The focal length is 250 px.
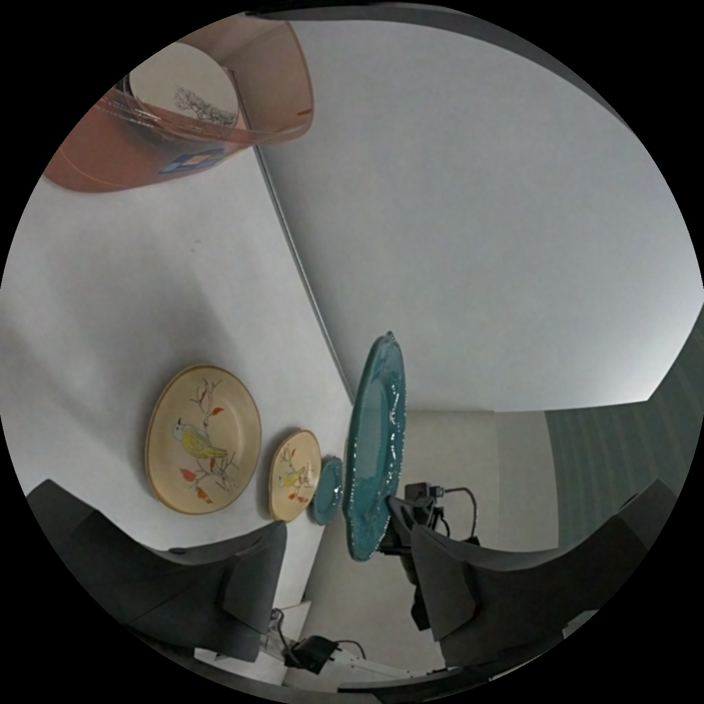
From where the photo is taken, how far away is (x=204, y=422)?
0.923 feet

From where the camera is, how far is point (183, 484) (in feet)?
0.751

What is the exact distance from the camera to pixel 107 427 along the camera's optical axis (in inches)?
6.18

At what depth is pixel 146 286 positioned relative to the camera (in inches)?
8.17

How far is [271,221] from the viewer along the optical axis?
0.427 m

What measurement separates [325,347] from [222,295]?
365mm

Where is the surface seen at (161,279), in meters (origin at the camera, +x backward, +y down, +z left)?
(-0.227, -0.088, 0.231)

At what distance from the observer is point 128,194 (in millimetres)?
157

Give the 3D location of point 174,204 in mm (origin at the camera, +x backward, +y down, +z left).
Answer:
(-223, -193, 234)

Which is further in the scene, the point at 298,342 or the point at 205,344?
the point at 298,342

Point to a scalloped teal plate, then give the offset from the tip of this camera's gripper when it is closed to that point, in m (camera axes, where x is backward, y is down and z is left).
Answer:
[378, 380], offset (-0.128, -0.059, -0.026)

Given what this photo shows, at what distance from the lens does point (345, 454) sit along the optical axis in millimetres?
152

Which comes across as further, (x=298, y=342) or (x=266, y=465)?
(x=298, y=342)

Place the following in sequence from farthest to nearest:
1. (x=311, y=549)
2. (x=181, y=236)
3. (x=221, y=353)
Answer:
(x=311, y=549), (x=221, y=353), (x=181, y=236)

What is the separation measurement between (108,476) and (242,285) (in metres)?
0.338

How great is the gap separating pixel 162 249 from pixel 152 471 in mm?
258

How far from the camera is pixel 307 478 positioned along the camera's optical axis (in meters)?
0.524

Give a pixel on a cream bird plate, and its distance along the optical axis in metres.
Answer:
(215,445), 0.295 metres

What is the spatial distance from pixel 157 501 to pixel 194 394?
153 millimetres
